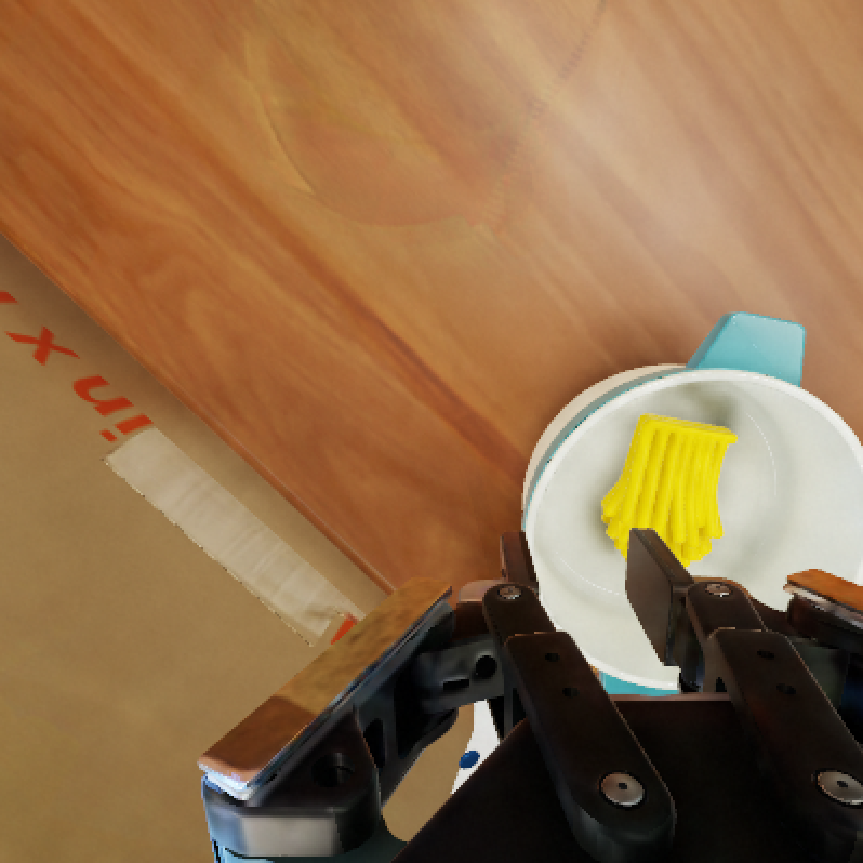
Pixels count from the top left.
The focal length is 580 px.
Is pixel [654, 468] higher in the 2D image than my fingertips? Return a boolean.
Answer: True
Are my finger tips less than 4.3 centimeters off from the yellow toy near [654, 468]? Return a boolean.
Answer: False
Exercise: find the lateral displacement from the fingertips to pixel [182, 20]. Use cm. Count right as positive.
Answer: -14.3
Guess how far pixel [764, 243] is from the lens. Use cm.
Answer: 23.3
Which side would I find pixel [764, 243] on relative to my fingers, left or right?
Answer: right
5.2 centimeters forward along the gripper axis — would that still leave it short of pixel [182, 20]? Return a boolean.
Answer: True
